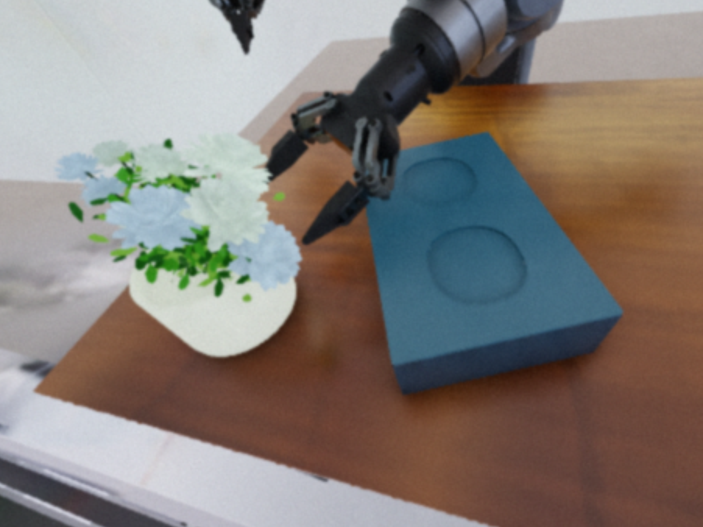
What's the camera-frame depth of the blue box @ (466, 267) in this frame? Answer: About 23.2 cm
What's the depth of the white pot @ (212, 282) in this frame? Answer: About 27.1 cm
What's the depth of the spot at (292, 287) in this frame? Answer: About 31.5 cm
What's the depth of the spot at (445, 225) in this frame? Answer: About 26.0 cm
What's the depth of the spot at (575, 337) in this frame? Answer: About 19.8 cm
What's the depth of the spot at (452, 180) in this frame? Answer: About 30.0 cm
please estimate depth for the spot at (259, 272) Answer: About 21.1 cm
